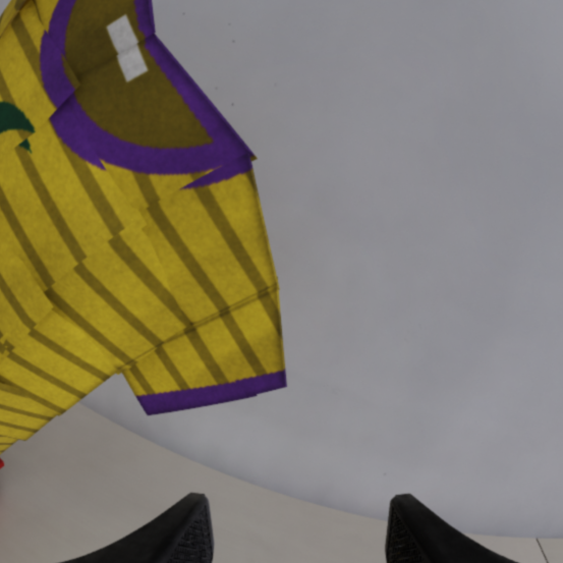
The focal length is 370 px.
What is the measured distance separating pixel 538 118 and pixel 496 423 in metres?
0.392

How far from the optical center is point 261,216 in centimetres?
18.5

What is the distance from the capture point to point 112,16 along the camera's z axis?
0.138m

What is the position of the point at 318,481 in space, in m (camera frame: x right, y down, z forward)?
(0.048, 0.287, 0.476)

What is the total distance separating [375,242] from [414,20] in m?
0.262

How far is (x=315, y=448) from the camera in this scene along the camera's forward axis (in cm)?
46.2

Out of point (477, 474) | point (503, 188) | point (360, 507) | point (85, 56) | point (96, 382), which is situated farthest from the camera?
point (360, 507)

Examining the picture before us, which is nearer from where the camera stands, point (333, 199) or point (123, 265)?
point (123, 265)

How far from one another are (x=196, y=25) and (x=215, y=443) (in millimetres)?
548

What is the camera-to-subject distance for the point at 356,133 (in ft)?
1.192

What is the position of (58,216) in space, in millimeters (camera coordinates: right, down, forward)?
(-116, -32, 166)

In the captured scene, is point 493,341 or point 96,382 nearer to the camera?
point 96,382

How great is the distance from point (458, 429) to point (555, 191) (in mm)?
325

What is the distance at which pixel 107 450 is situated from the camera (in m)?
0.453

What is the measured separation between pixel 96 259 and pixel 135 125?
0.230 ft

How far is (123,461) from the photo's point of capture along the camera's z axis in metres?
0.447

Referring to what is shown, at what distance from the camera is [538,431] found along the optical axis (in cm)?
40.6

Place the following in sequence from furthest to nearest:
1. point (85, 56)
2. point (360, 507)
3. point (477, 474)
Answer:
point (360, 507)
point (477, 474)
point (85, 56)

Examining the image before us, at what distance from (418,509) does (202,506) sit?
0.051 m

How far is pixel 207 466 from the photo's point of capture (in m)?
0.499

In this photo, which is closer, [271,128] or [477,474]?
[271,128]

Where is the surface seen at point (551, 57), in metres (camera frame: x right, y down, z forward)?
(0.318, -0.266, 0.296)

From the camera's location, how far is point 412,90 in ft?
1.120
